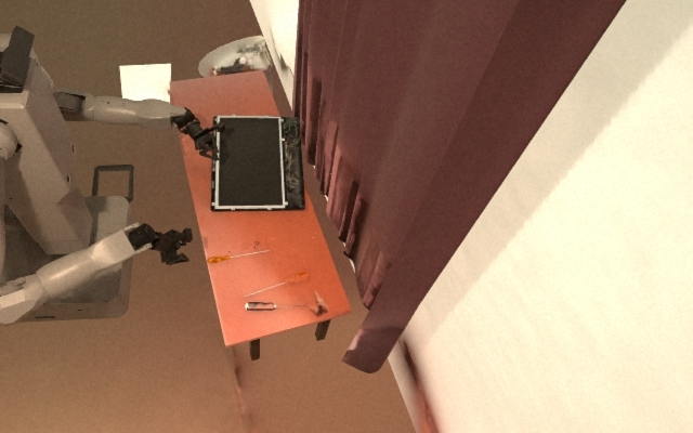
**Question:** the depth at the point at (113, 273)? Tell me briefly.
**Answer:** Looks like 2.29 m.

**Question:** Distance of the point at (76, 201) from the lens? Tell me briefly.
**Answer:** 2.07 m from the camera.

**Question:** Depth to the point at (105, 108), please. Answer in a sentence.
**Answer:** Its depth is about 2.08 m.

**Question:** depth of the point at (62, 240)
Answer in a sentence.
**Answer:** It's about 2.08 m away.

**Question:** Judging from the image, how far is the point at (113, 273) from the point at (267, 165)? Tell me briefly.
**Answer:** Somewhere around 0.78 m.

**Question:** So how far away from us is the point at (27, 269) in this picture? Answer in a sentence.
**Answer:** The depth is 2.09 m.

